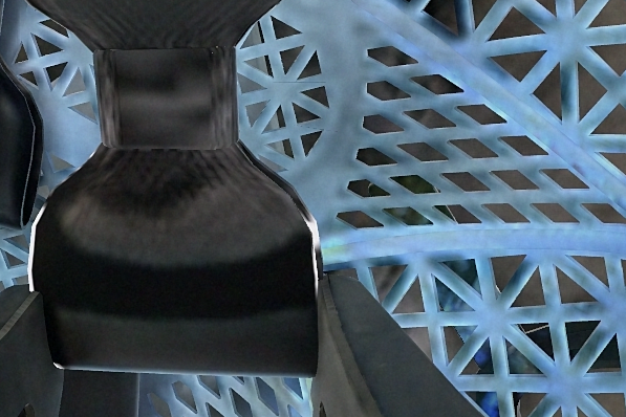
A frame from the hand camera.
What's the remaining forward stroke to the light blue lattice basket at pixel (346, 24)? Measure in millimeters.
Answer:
43
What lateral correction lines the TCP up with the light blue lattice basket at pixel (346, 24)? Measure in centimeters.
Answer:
2.3 right
